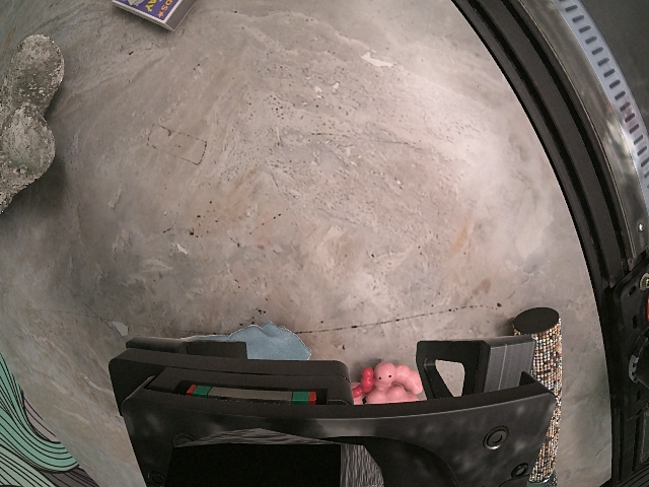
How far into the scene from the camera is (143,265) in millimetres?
246

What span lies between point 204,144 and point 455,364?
0.860 ft

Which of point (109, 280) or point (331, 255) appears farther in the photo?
point (109, 280)

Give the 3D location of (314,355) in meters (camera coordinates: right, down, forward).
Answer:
(-0.008, 0.088, 0.247)

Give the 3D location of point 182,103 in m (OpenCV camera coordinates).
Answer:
(-0.110, -0.108, 0.220)

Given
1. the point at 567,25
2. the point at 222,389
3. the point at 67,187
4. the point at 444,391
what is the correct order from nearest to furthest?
the point at 222,389
the point at 444,391
the point at 567,25
the point at 67,187

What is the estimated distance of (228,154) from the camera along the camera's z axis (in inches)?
8.85

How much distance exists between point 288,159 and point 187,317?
0.498ft

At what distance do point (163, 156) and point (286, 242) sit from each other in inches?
4.71

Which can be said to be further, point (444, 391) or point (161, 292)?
point (161, 292)

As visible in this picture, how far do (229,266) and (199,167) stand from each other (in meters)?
0.078

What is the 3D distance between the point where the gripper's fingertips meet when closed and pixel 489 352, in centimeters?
8.9

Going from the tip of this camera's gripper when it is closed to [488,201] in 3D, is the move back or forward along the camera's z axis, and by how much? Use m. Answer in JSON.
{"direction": "forward", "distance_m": 0.056}

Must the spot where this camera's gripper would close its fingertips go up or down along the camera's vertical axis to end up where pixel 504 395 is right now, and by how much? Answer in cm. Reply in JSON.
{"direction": "up", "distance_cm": 2.6}

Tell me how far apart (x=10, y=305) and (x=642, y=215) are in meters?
0.712

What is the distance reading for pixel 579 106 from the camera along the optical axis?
0.194 metres

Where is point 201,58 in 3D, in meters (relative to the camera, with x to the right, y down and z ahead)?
(-0.095, -0.143, 0.213)

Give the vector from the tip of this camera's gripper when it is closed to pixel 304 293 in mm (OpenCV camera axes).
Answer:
(-19, -22, 79)

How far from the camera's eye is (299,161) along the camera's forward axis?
222 mm

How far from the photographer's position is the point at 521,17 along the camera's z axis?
0.186 meters

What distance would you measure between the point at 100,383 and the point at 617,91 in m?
0.587

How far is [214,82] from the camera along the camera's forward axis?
21.6 cm

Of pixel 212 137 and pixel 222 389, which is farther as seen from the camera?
pixel 212 137

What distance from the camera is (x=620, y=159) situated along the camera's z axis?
194 mm

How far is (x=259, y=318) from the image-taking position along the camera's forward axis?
24.5 centimetres

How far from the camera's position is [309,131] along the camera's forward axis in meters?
0.218

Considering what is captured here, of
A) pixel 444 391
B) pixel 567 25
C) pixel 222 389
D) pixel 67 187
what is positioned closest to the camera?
pixel 222 389
